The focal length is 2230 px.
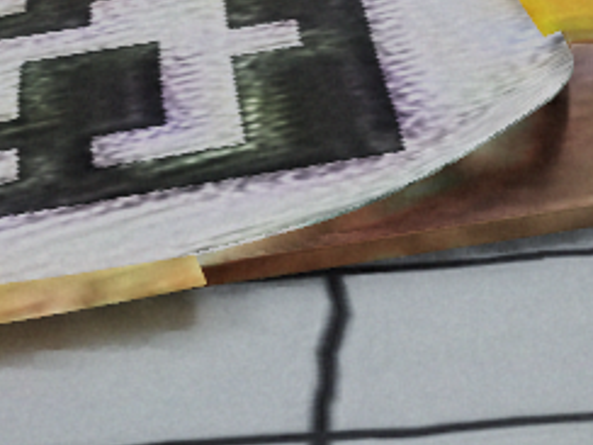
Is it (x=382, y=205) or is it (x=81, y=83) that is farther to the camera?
(x=81, y=83)

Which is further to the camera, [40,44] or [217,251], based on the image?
[40,44]

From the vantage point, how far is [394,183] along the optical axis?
27.5 cm

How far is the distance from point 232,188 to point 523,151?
0.124 ft

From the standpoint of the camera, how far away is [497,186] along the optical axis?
278 millimetres

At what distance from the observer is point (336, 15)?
0.34 meters

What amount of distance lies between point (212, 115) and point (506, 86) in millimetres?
40

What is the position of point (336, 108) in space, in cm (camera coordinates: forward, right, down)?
(30.4, 0.5, -1.6)

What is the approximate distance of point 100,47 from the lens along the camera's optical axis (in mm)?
334

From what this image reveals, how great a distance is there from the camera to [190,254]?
27.0cm

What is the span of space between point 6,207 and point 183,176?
0.02m

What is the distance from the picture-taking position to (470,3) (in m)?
0.33

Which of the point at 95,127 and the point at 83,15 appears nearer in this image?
the point at 95,127

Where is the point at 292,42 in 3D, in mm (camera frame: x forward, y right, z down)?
(327, -1, -26)

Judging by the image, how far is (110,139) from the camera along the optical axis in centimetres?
30.4

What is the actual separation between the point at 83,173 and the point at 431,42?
0.06 meters

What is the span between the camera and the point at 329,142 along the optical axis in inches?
11.60
